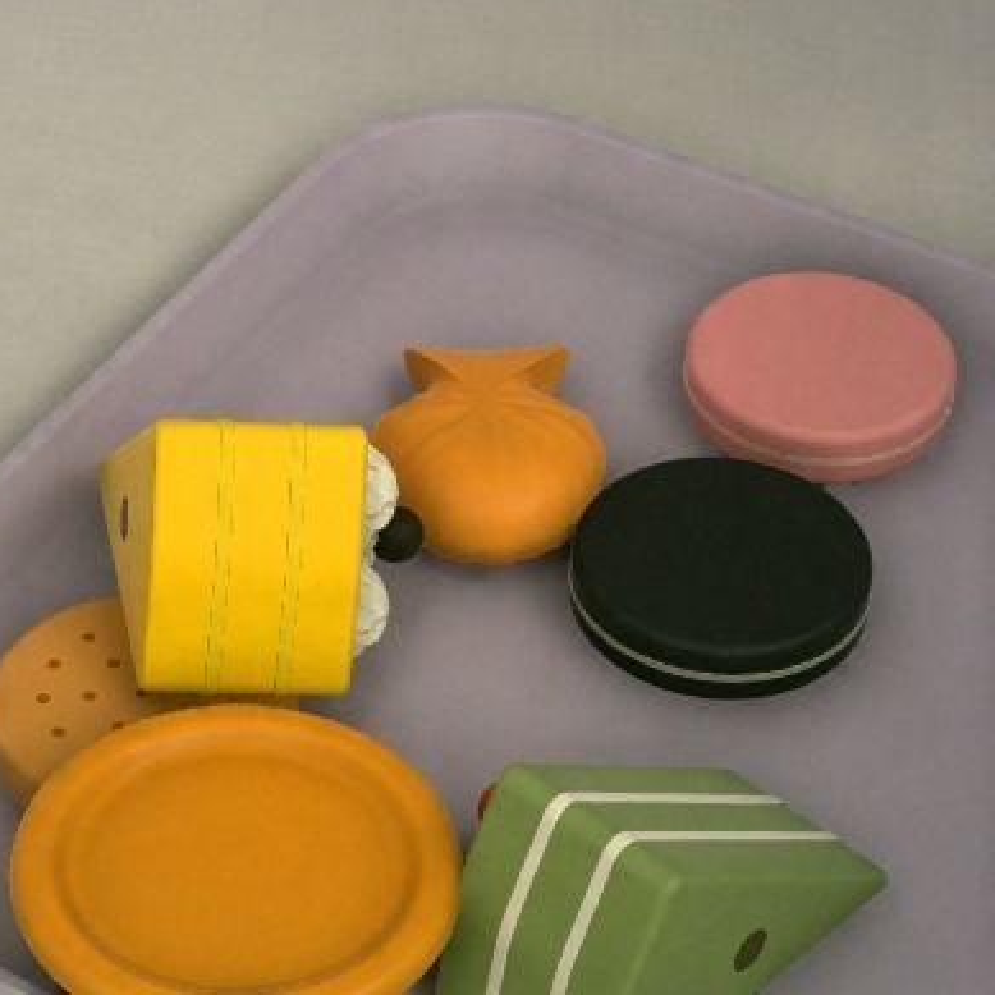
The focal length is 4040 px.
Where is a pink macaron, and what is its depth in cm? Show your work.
Pixel: (876, 382)
Endpoints: (688, 337), (951, 413)
Apparent size = sqrt((951 - 688)^2 + (413 - 337)^2) = 274 px
Actual size: about 4.5 cm
Depth = focal length * actual size / apparent size = 4040 * 4.5 / 274 = 66.4 cm
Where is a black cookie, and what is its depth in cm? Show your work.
Pixel: (753, 533)
Endpoints: (568, 578), (871, 578)
Apparent size = 871 - 568 = 303 px
Actual size: about 4.7 cm
Depth = focal length * actual size / apparent size = 4040 * 4.7 / 303 = 62.7 cm
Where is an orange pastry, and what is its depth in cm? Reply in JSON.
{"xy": [464, 428], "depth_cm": 64.3}
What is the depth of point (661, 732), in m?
0.615
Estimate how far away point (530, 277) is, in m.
0.701
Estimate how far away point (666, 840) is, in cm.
55.2
